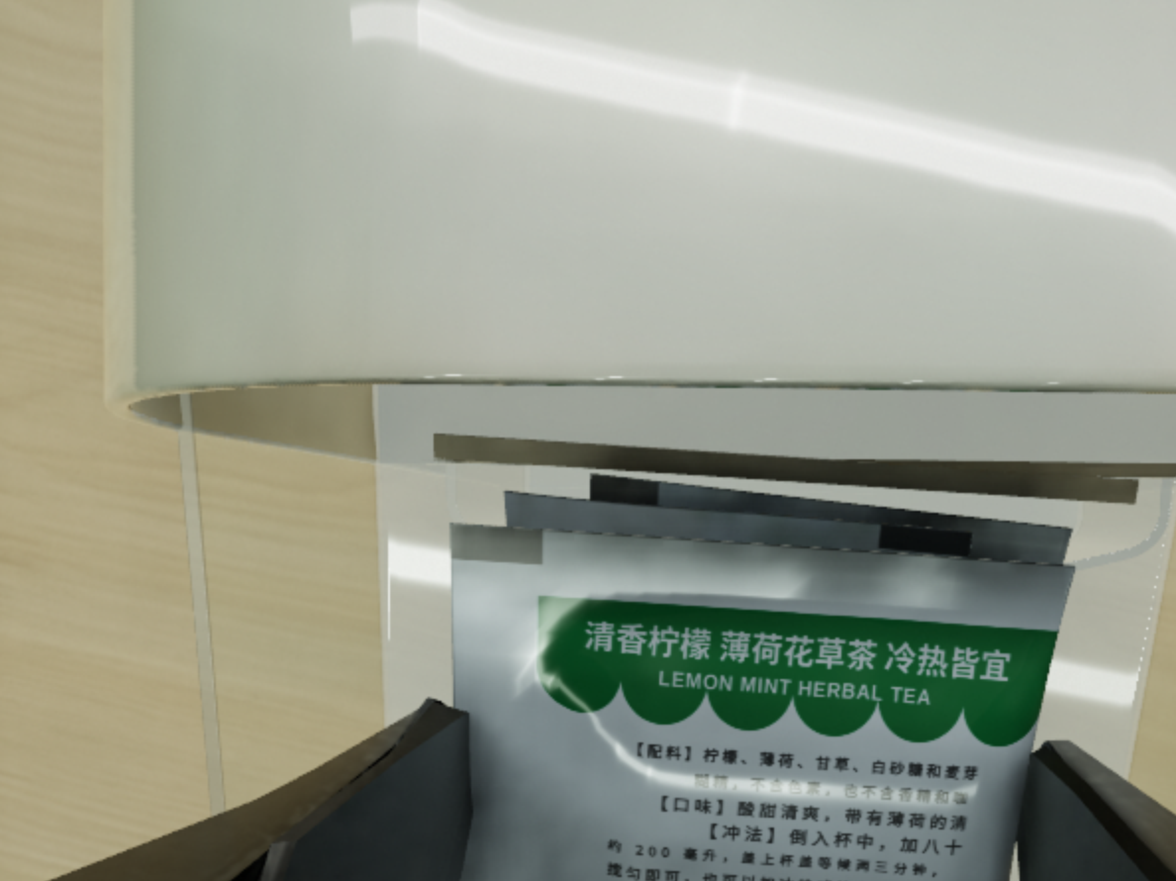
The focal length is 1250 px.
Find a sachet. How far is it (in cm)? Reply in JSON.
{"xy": [771, 783], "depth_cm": 14.2}
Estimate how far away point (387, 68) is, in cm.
7.9
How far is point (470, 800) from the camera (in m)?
0.147
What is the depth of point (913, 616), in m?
0.140
